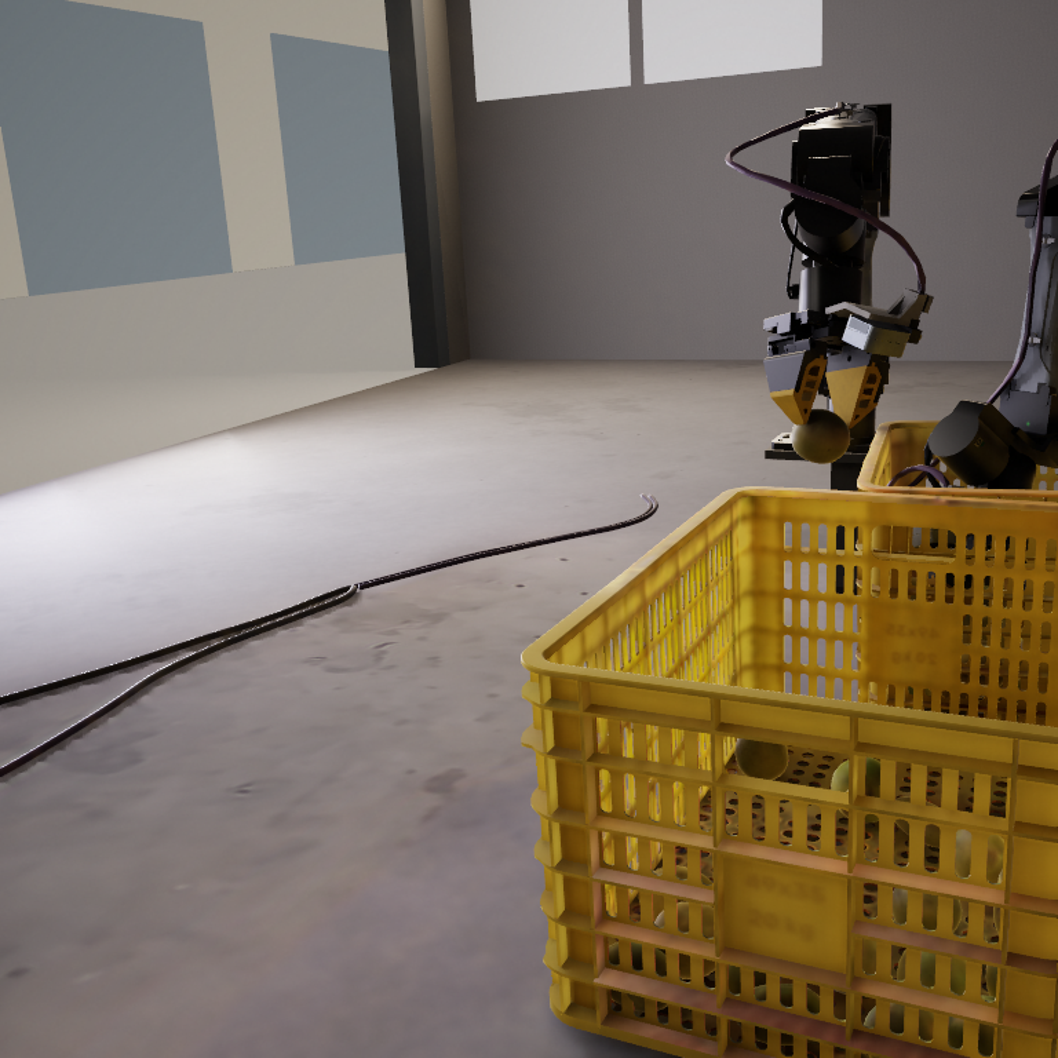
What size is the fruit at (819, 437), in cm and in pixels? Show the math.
Real size ≈ 5.0 cm
Opposite edges: (799, 455), (842, 419)
Size in the image = √((842 − 799)² + (455 − 419)²) = 56 px
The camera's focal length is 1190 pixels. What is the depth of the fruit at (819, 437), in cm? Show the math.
Distance from the camera = focal length × real size / size in the image = 1190 × 5.0 / 56 = 106.2 cm
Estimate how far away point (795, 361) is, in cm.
106.0
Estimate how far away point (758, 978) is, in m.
0.781
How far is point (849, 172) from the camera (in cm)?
100.2
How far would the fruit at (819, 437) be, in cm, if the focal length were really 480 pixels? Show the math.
Distance from the camera = focal length × real size / size in the image = 480 × 5.0 / 56 = 42.9 cm
